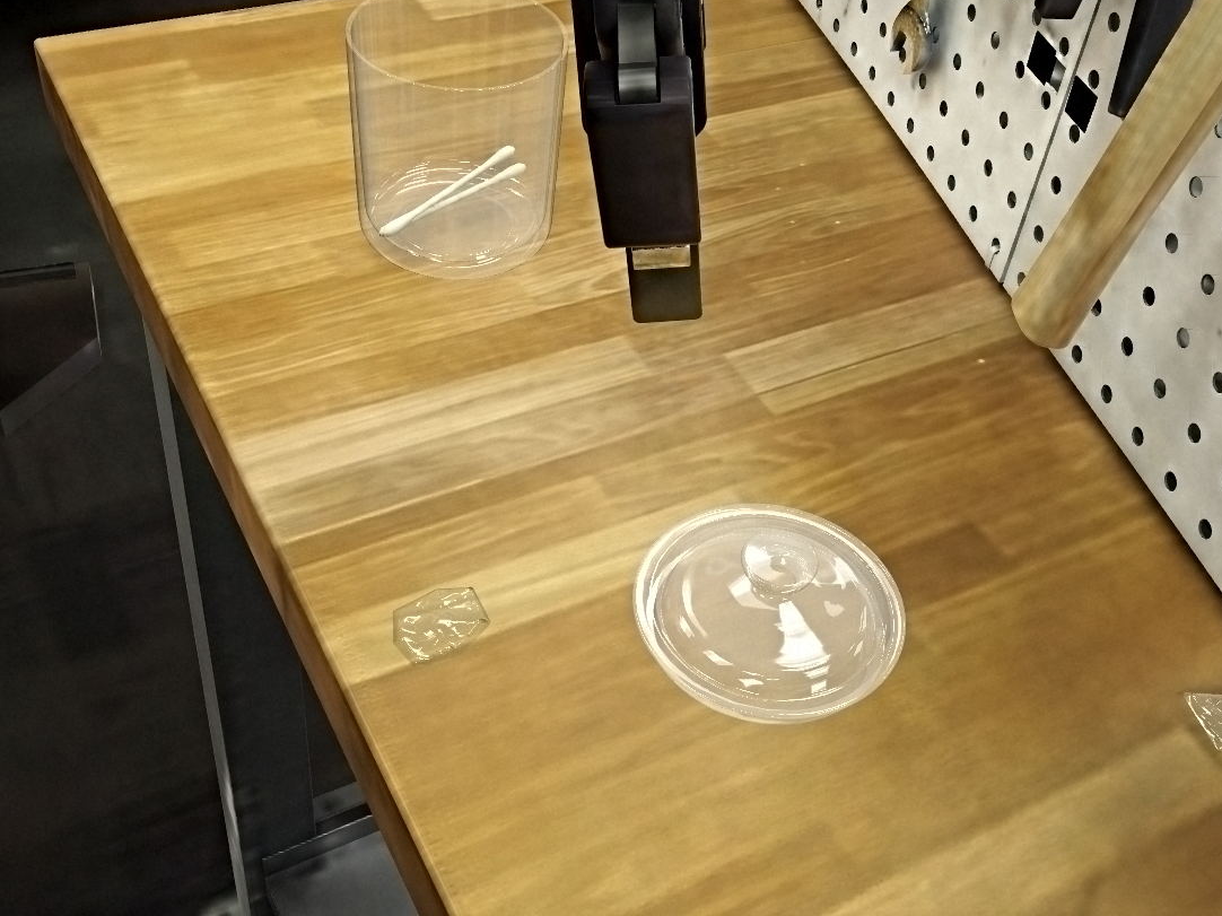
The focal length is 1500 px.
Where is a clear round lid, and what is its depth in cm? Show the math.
Location: (814, 593)
Opposite edges: (633, 614), (904, 614)
Size in pixels = 904 - 633 = 271 px
True size ≈ 9.3 cm
Depth = focal length * true size / size in pixels = 1500 * 9.3 / 271 = 51.5 cm
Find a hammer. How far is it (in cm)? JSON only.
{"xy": [1190, 114], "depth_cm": 45.2}
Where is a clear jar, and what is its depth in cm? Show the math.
Location: (490, 108)
Opposite edges: (352, 129), (561, 129)
Size in pixels = 561 - 352 = 209 px
True size ≈ 8.4 cm
Depth = focal length * true size / size in pixels = 1500 * 8.4 / 209 = 60.3 cm
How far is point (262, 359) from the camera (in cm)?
58.4
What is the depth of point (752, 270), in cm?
66.8
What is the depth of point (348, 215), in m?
0.661
